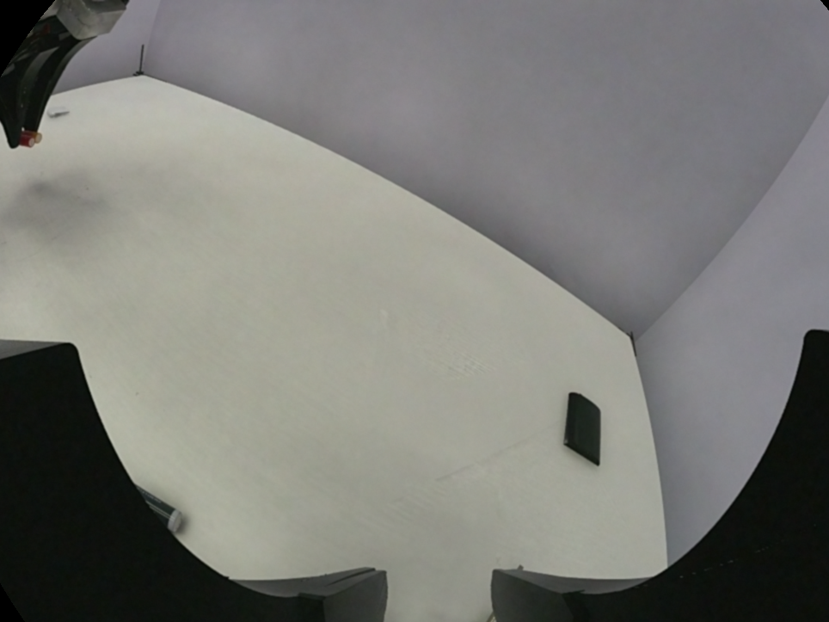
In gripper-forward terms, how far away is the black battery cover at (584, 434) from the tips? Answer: 16.4 centimetres
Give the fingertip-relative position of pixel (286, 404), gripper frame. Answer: Left: 8.3 centimetres / up: 2.2 centimetres / forward: 8.8 centimetres
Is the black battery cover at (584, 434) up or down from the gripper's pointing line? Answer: Down
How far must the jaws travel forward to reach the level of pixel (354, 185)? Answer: 33.8 centimetres
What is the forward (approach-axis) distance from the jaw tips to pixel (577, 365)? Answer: 25.5 centimetres
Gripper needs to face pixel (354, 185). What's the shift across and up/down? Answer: Left: 10.3 centimetres / up: 20.8 centimetres
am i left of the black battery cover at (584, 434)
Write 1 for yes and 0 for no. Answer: 1
